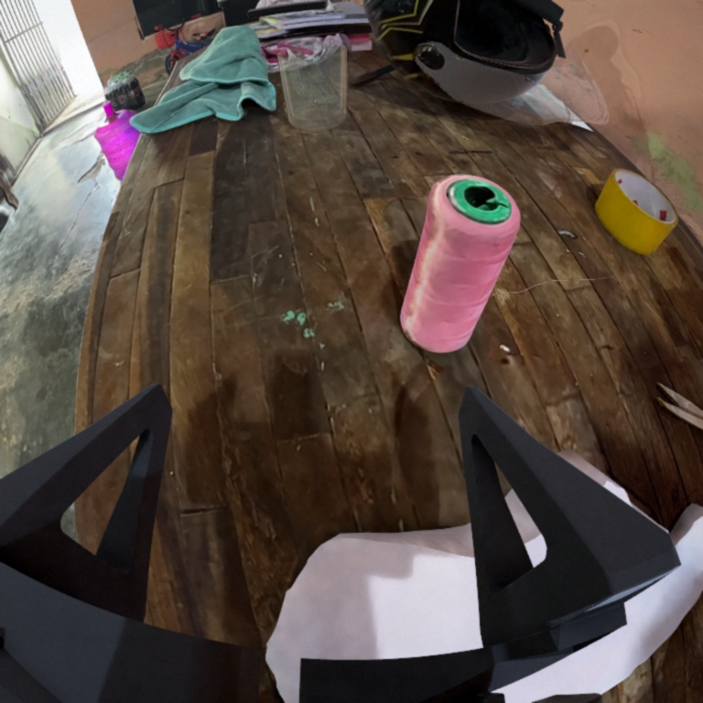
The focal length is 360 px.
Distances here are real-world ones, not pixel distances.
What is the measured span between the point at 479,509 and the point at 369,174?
0.328 meters

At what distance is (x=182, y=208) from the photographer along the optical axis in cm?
32.0

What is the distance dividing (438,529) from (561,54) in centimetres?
59.3

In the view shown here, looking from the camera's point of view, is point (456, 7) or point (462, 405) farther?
point (456, 7)

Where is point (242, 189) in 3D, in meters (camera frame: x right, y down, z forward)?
(-0.111, -0.165, 0.328)

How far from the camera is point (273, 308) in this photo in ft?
0.849

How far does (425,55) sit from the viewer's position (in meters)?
0.287

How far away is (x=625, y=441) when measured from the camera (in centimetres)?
20.4

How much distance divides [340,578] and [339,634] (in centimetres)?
3.2

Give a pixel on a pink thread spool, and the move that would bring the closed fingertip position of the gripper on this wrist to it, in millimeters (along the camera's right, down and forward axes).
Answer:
(477,226), offset (68, -69, 30)

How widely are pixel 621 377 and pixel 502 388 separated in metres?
0.110

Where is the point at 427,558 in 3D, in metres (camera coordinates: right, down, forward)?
(0.038, 0.102, 0.154)

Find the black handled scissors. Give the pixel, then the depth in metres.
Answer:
(690,416), 0.199 metres

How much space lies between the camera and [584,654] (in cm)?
11.2

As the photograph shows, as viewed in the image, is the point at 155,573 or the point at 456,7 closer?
the point at 155,573

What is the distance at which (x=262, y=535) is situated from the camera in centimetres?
18.8

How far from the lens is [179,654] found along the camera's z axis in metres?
0.031

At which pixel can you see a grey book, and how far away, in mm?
[351, 7], 484 mm

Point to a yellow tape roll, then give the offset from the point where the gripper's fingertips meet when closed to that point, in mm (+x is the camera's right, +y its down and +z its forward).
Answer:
(625,190), offset (335, -204, 193)

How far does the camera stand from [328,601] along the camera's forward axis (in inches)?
6.01

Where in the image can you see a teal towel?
(231, 70)

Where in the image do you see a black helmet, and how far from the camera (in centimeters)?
(437, 51), 27.7 centimeters

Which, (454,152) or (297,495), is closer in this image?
(297,495)
